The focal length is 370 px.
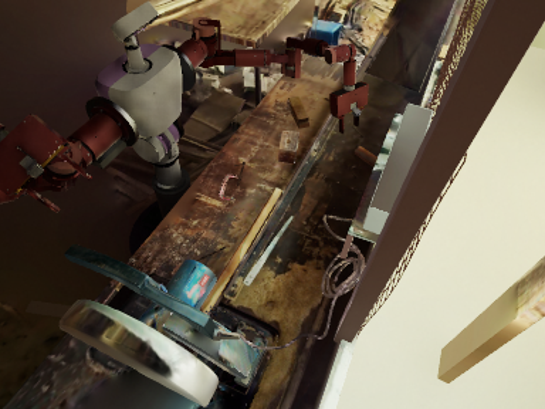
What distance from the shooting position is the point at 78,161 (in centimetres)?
101.4

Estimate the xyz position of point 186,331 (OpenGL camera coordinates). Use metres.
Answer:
(-0.196, -0.292, -0.866)

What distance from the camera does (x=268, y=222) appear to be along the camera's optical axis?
1.30 m

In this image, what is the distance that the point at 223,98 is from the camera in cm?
300.4

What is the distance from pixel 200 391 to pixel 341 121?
1062mm

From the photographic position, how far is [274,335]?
3.477 feet

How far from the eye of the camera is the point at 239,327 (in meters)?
1.06

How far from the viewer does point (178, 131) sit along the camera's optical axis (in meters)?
1.44

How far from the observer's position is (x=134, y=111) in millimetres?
1155

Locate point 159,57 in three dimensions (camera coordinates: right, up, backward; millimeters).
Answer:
(-363, 475, -1221)

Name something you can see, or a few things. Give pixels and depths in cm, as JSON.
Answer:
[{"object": "blue chop saw", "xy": [159, 317], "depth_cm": 87.3}, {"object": "long metal rail", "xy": [246, 267], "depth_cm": 120.3}, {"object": "long wooden strip", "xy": [215, 298], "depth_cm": 108.6}]

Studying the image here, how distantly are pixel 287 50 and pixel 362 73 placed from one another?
1.686ft

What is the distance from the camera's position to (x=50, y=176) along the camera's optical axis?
102.2 centimetres

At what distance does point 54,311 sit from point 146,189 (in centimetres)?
87.3

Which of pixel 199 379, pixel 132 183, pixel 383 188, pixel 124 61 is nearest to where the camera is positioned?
pixel 383 188

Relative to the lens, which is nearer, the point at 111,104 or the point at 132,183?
the point at 111,104

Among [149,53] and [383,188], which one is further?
[149,53]

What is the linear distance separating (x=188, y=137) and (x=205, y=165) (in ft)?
1.33
